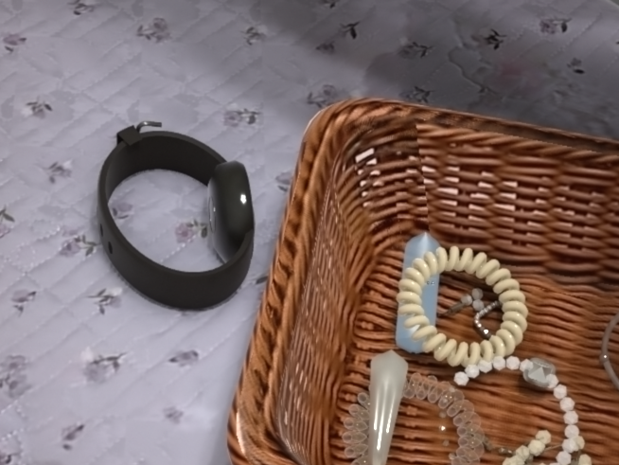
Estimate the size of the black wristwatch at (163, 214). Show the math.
True size ≈ 7.2 cm
Edge pixels: (97, 182), (251, 257)
Apparent size = sqrt((251 - 97)^2 + (257 - 182)^2) = 171 px
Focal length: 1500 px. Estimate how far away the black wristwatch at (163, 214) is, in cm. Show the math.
Depth = focal length * true size / apparent size = 1500 * 7.2 / 171 = 63.2 cm
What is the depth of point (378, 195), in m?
0.626
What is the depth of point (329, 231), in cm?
59.7
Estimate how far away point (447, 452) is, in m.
0.580
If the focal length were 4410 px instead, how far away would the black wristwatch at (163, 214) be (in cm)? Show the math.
Depth = focal length * true size / apparent size = 4410 * 7.2 / 171 = 185.7 cm
